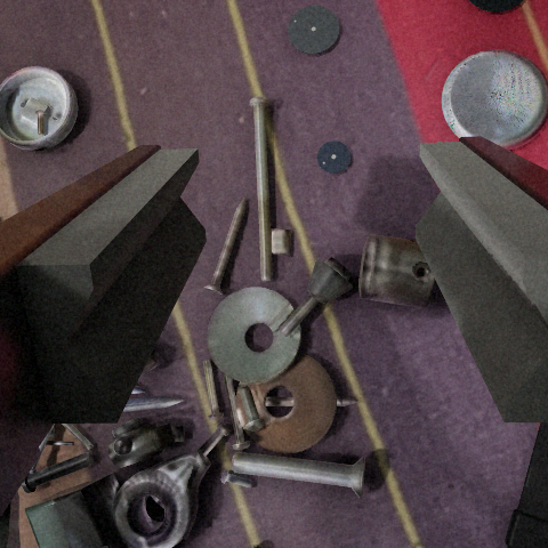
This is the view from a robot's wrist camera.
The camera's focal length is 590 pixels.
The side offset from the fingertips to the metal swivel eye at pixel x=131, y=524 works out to 5 cm to the left.
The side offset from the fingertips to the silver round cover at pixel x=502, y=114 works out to 6 cm to the right.
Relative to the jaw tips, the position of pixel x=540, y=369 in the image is lower.
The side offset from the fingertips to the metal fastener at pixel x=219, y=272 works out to 3 cm to the left.
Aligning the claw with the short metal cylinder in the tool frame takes 2 cm to the right and 3 cm down.
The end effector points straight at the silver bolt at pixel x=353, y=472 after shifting 1 cm to the right and 8 cm down.
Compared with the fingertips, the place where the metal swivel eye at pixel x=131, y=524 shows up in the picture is lower.
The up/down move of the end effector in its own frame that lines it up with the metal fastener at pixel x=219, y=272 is 4 cm down.
